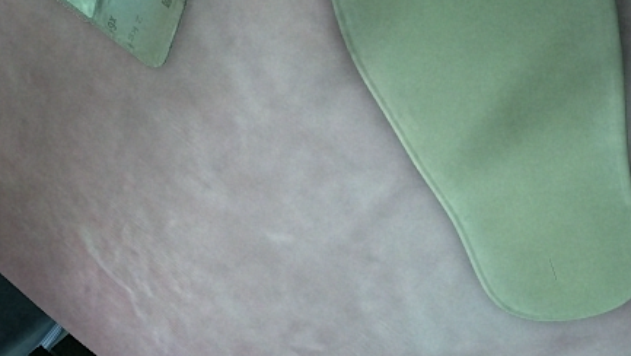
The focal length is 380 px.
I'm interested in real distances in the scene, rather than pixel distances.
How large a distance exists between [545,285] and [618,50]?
0.430ft

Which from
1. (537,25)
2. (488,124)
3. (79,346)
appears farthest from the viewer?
(79,346)

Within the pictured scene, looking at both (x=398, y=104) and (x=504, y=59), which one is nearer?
(x=504, y=59)

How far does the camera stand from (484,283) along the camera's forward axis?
23.9 centimetres

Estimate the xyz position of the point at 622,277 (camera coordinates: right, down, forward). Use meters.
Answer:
(0.163, 0.052, 0.212)

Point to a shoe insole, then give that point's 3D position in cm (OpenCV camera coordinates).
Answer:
(426, 5), at (5.4, -8.5, 18.5)

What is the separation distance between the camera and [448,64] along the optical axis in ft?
0.632

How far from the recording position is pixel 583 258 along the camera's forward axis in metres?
0.214

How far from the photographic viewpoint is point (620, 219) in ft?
0.654

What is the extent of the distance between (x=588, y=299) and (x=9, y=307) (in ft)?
2.449

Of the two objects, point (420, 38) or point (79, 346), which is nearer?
point (420, 38)

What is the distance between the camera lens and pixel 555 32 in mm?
173

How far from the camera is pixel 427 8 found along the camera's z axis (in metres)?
0.185

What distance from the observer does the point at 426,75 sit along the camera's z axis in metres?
0.198

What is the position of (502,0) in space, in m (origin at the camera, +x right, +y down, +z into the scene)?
(0.085, -0.082, 0.175)

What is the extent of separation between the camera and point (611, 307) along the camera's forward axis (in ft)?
0.723

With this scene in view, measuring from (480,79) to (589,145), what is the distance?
0.060 m

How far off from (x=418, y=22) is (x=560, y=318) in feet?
0.622
